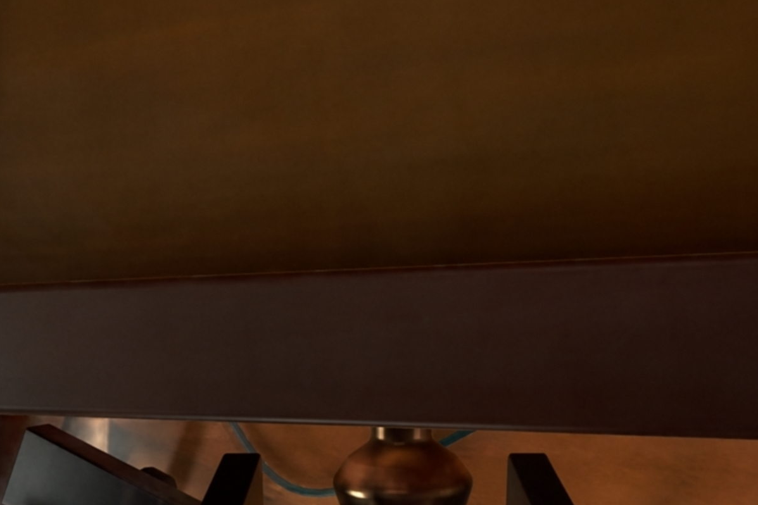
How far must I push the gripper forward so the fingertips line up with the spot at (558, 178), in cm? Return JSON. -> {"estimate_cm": 2.4}
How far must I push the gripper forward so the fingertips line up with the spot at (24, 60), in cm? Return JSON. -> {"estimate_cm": 8.2}
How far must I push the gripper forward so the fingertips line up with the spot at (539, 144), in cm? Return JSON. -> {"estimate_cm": 2.8}
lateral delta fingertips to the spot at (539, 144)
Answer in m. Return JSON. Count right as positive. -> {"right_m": 0.035}
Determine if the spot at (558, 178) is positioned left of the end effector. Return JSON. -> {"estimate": false}
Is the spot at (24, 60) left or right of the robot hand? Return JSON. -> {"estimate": "left"}
